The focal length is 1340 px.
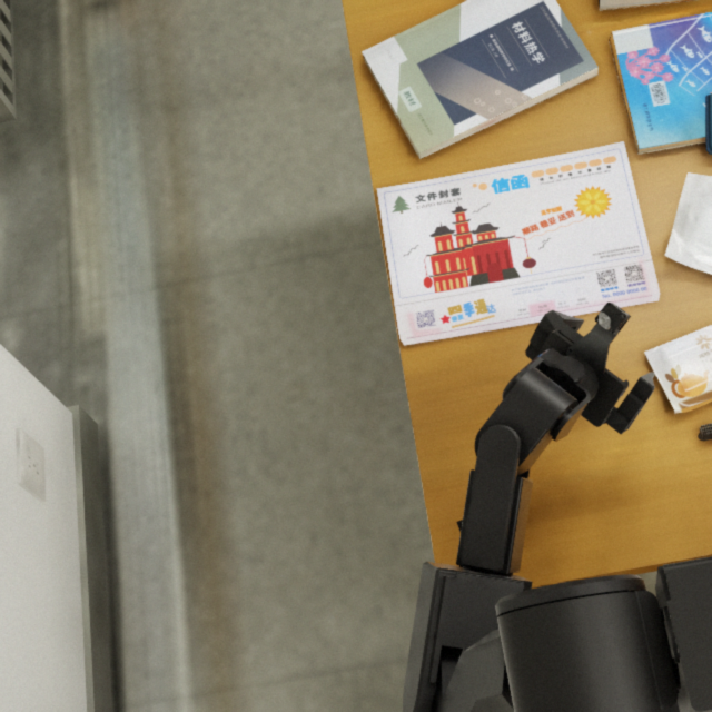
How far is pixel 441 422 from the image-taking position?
5.310ft

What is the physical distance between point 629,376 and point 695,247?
186mm

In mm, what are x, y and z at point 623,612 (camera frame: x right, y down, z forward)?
(203, 195, 1017)

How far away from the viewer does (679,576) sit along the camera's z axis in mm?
1011

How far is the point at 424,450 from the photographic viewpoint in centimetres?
160.8

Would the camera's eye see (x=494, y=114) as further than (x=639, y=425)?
Yes

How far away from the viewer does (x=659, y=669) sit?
1.016 metres

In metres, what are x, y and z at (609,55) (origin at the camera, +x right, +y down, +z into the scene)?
(0.338, -0.402, 1.785)

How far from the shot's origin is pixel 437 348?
65.28 inches

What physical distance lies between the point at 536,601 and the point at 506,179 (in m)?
0.826

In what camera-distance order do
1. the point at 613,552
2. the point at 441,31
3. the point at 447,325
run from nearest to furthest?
the point at 613,552 < the point at 447,325 < the point at 441,31

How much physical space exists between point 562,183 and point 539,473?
0.391m

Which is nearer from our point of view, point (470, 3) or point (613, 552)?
point (613, 552)

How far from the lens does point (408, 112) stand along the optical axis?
5.843ft

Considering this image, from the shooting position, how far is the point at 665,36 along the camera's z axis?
1761 millimetres

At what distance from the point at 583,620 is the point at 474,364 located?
662 mm

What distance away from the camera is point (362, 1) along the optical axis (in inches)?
74.50
